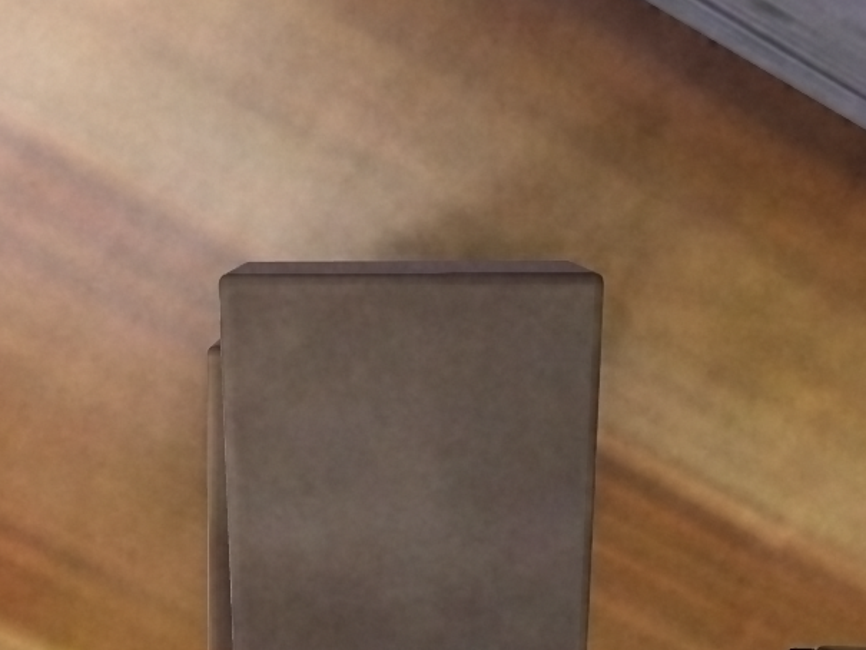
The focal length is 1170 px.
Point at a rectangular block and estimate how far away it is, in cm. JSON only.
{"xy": [422, 594], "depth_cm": 9.2}
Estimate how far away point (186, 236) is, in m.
0.144
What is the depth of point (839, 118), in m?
0.139
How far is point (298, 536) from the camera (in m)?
0.091
